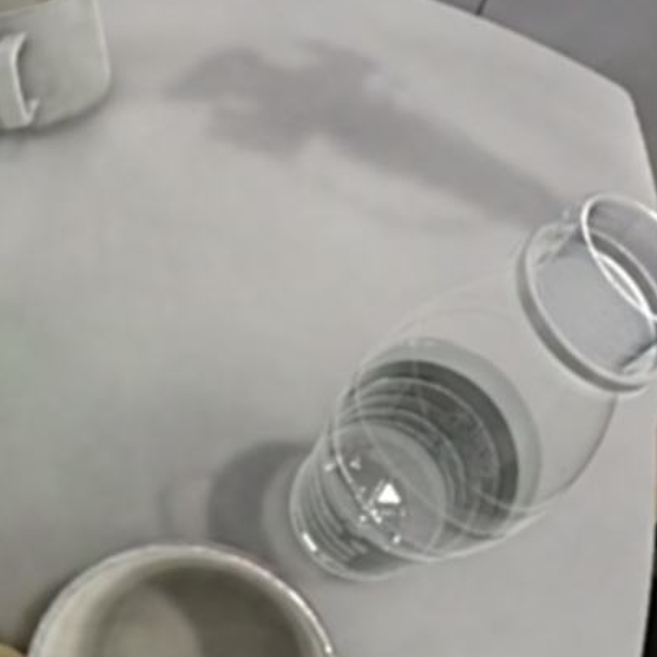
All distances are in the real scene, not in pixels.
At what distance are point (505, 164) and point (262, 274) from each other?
0.210 meters

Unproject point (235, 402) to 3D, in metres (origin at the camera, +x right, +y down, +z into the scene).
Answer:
(-0.041, 0.032, 0.230)

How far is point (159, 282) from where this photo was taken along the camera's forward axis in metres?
0.255

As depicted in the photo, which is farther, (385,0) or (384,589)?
(385,0)

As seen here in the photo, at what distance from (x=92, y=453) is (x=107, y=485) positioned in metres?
0.016

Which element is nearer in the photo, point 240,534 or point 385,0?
point 240,534

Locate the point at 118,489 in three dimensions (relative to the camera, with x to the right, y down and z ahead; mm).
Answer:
(-88, 65, 200)

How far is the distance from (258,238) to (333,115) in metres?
0.130

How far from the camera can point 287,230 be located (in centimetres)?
28.7

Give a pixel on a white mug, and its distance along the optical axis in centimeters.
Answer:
(20,54), 24.8 centimeters

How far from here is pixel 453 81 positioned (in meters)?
0.413

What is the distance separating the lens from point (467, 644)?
192mm

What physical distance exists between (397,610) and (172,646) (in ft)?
0.306

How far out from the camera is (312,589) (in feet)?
0.637

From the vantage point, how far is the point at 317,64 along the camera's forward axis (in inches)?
15.16

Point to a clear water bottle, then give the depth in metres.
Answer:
(407, 436), 0.097 metres

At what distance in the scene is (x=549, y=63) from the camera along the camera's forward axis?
1.607 ft

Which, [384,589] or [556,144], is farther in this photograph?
[556,144]

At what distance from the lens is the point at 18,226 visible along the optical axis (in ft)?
0.848
